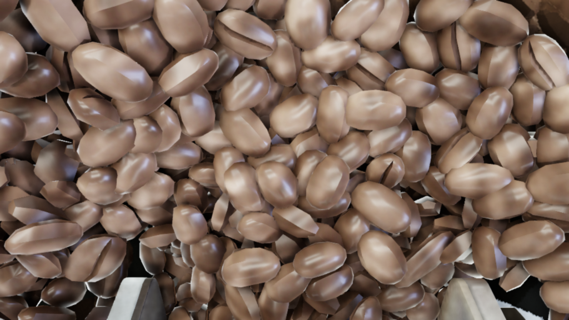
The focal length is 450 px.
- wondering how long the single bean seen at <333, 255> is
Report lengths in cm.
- Roughly 1.0 cm
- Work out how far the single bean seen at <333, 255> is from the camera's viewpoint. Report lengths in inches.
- Roughly 3.3 in
